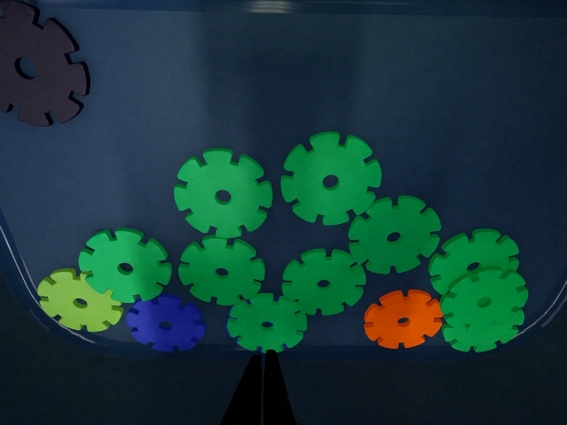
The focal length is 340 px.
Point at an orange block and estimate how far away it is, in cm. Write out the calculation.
Location: (400, 332)
Opposite edges: (365, 321), (442, 316)
Size in the image = √((442 − 365)² + (321 − 316)²) = 77 px
True size ≈ 3.2 cm
Depth = focal length × true size / size in the image = 340 × 3.2 / 77 = 14.1 cm
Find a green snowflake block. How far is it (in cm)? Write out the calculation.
Location: (202, 218)
Opposite edges: (177, 177), (267, 208)
Size in the image = √((267 − 177)² + (208 − 177)²) = 95 px
True size ≈ 3.1 cm
Depth = focal length × true size / size in the image = 340 × 3.1 / 95 = 11.1 cm
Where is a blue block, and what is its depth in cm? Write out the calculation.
Location: (190, 313)
Opposite edges: (133, 307), (201, 339)
Size in the image = √((201 − 133)² + (339 − 307)²) = 75 px
True size ≈ 3.1 cm
Depth = focal length × true size / size in the image = 340 × 3.1 / 75 = 14.1 cm
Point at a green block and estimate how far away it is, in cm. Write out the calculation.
Location: (308, 301)
Opposite edges: (291, 281), (365, 281)
Size in the image = 365 − 291 = 74 px
True size ≈ 2.9 cm
Depth = focal length × true size / size in the image = 340 × 2.9 / 74 = 13.3 cm
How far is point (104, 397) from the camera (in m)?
0.140
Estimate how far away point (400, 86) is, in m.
0.100
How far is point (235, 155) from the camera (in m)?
0.111
